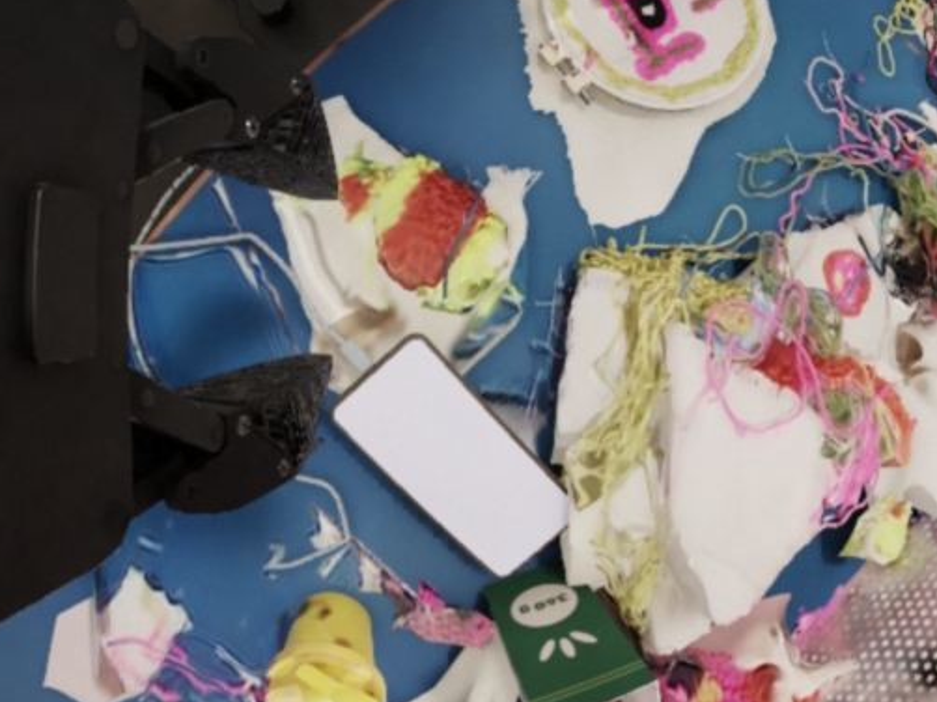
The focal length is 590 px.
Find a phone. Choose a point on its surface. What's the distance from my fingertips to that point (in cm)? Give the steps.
Where the fingertips would meet: pixel (326, 277), depth ≈ 19.7 cm
Phone: pixel (465, 491), depth ≈ 34.0 cm
Forward = object depth - fingertip depth = 34.0 - 19.7 = 14.3 cm
Right of the fingertips ≈ 3.1 cm
Down from the fingertips ≈ 11.8 cm
Straight-line distance = √(forward² + right² + down²) = √(14.3² + 3.1² + 11.8²) = 18.8 cm
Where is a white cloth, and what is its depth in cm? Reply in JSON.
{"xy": [766, 482], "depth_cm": 32.5}
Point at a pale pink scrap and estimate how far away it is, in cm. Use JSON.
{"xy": [133, 671], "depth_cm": 32.9}
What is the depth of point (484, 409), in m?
0.337
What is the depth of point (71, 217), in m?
0.054
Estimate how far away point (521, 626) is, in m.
0.336
